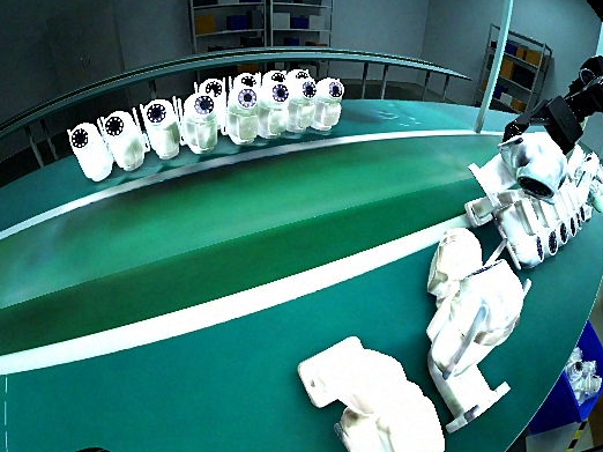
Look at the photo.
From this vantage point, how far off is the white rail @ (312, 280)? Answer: Maybe 41.7 cm.
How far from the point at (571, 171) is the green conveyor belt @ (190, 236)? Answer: My estimate is 154.6 cm.
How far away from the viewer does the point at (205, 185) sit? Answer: It's about 59.2 cm away.
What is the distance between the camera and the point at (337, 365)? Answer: Looks like 24.8 cm.
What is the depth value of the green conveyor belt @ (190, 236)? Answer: Estimated at 47.2 cm.
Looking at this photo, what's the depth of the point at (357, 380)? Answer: 20.9 cm from the camera.
